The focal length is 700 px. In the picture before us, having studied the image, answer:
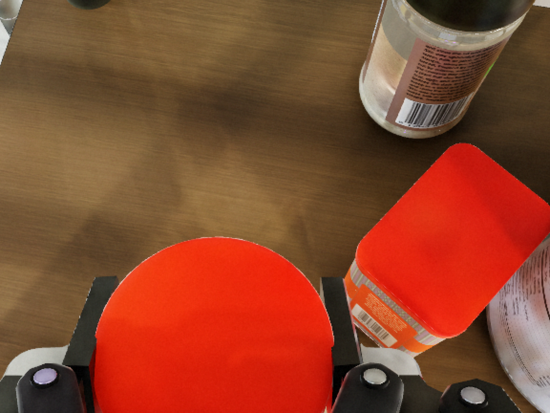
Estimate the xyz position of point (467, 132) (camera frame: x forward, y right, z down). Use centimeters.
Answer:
(34.7, 9.5, -3.7)

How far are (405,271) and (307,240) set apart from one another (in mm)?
90

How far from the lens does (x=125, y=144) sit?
34.1cm

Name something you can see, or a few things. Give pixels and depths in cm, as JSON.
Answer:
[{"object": "small spice bottle", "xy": [399, 69], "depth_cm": 29.6}]

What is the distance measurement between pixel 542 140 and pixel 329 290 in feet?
0.71

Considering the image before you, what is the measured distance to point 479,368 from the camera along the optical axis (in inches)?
12.19

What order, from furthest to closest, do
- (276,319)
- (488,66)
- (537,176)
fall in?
(537,176) > (488,66) > (276,319)

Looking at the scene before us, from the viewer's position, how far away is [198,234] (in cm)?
32.7

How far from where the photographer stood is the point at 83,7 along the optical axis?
1.191 feet

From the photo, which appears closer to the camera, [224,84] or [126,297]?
[126,297]

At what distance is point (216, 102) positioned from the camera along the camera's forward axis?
1.146 feet

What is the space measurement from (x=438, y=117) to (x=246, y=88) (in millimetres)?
96

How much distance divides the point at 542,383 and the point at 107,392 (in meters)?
0.20

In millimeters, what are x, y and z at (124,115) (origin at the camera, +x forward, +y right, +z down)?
(346, -75, -46)

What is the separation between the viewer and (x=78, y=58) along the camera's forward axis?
0.36 meters

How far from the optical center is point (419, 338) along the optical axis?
25.7cm

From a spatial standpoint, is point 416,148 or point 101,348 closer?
point 101,348

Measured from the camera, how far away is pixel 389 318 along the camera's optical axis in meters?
0.27
